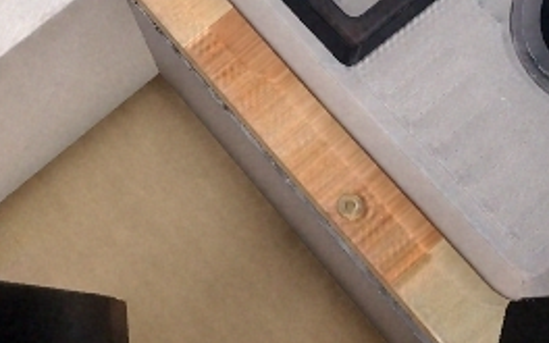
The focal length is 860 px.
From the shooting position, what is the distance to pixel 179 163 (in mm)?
332

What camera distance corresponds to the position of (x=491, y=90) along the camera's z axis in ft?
0.749

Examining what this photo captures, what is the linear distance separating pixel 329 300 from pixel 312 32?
120 millimetres

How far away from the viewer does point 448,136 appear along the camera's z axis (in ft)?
0.741

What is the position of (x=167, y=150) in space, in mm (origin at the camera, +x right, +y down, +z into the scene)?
(-42, -8, 334)

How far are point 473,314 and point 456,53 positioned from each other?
6.8 centimetres

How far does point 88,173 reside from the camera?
0.334 m

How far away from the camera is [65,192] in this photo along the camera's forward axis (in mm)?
333

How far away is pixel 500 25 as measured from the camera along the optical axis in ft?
0.762

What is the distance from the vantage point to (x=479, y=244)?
221 mm

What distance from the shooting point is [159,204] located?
329mm

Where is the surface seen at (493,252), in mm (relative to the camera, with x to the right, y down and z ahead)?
(54, 20, 219)

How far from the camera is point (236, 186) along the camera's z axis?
32.9 centimetres

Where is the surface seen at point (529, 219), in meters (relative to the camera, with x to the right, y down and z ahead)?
(0.063, 0.012, 0.220)
